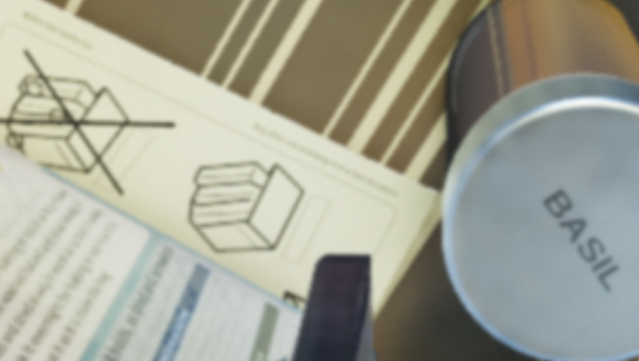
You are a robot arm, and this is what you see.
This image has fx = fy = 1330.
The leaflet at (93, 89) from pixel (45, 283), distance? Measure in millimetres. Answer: Somewhere around 56 mm.
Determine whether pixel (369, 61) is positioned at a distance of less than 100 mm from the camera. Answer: No
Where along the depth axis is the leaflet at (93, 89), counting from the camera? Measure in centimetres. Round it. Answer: It's roughly 29 cm from the lens.
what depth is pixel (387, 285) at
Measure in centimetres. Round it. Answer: Maybe 30 cm.
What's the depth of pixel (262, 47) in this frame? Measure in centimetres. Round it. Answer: Estimated at 29 cm.
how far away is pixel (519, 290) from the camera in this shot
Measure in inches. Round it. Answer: That's 8 in.
